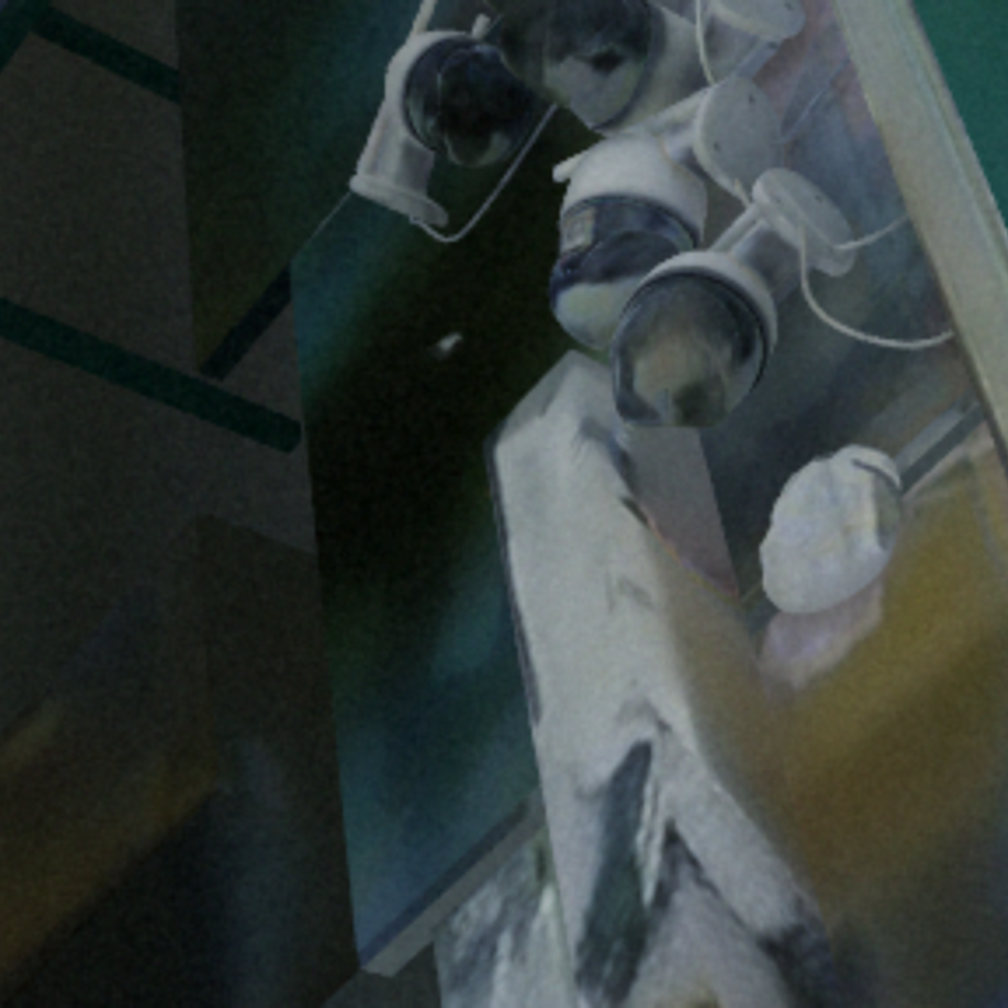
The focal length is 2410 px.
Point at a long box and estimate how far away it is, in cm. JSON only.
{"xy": [673, 820], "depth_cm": 116.6}
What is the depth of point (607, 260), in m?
1.422
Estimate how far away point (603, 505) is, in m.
1.303
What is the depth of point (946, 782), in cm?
117.2
